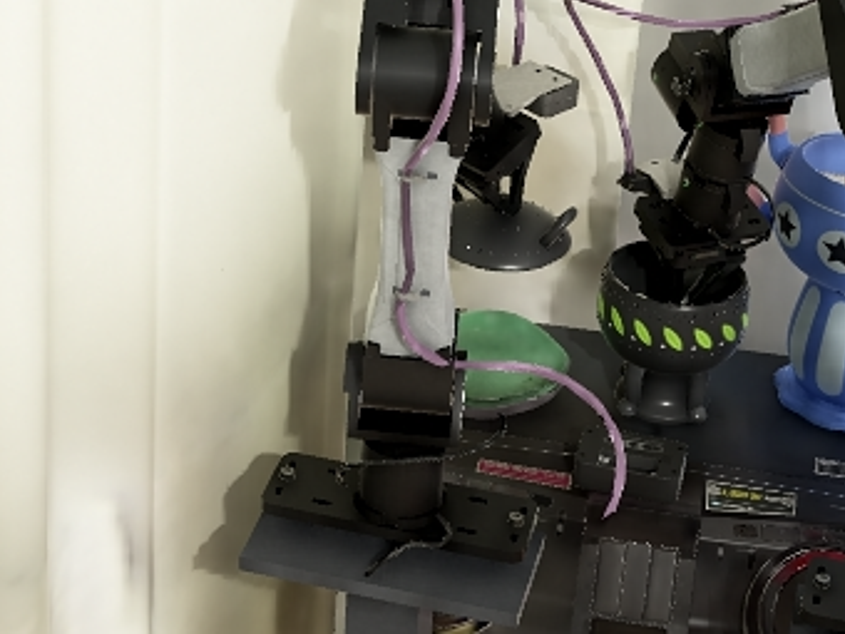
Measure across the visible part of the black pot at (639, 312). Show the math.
Actual size ~ 11.7 cm
Edges: (599, 319), (732, 354)
Apparent size = sqrt((732 - 599)**2 + (354 - 319)**2) = 138 px
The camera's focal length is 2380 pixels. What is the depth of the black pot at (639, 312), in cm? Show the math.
Depth = focal length * actual size / apparent size = 2380 * 11.7 / 138 = 201.8 cm
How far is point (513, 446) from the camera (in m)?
2.02
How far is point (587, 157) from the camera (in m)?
2.16
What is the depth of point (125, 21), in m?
1.67
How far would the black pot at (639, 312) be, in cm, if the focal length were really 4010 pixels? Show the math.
Depth = focal length * actual size / apparent size = 4010 * 11.7 / 138 = 340.0 cm
